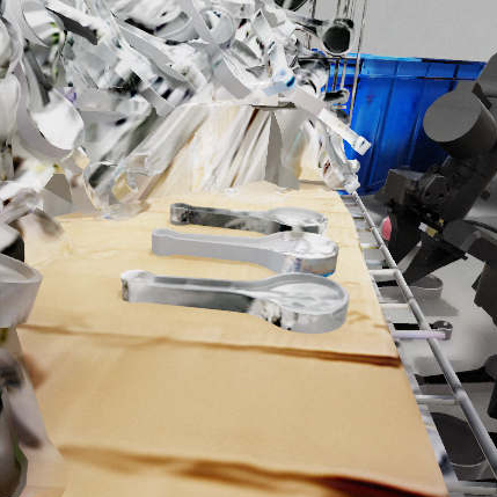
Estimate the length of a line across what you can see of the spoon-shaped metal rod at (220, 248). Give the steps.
Physical size: about 14.0 cm
Endpoints: (151, 245), (338, 255)
Apparent size = sqrt((338 - 151)^2 + (255 - 245)^2) = 187 px
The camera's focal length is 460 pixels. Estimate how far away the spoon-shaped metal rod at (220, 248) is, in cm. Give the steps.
Depth = focal length * physical size / apparent size = 460 * 14.0 / 187 = 34.4 cm
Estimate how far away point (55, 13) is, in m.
0.420
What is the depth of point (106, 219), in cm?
42.6
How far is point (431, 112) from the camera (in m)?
0.490
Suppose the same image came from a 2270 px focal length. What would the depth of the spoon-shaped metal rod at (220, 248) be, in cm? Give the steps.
Depth = focal length * physical size / apparent size = 2270 * 14.0 / 187 = 169.9 cm
